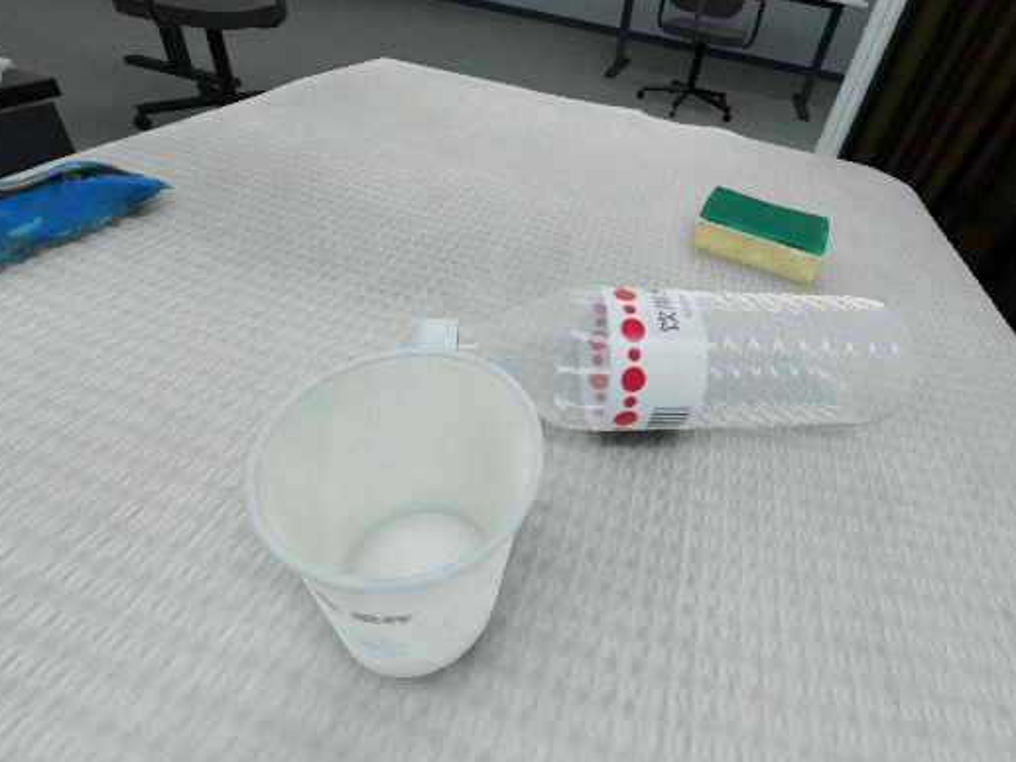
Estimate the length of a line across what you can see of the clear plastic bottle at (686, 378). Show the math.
Real span ~ 6.1 cm
Opposite edges: (686, 289), (686, 428)
Span in the image = 428 - 289 = 139 px
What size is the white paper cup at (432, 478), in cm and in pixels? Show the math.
Real span ~ 6.7 cm
Opposite edges: (305, 582), (529, 399)
Span in the image = sqrt((529 - 305)**2 + (582 - 399)**2) = 289 px
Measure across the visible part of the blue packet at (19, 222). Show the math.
Real span ~ 3.9 cm
Opposite edges: (9, 181), (26, 249)
Span in the image = sqrt((26 - 9)**2 + (249 - 181)**2) = 70 px
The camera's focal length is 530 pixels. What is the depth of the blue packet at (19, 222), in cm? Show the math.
Distance = focal length * real span / span in the image = 530 * 3.9 / 70 = 29.5 cm
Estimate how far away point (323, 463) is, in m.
0.15
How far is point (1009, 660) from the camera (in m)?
0.19
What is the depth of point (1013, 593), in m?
0.21
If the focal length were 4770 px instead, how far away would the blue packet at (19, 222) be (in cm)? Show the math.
Distance = focal length * real span / span in the image = 4770 * 3.9 / 70 = 265.8 cm
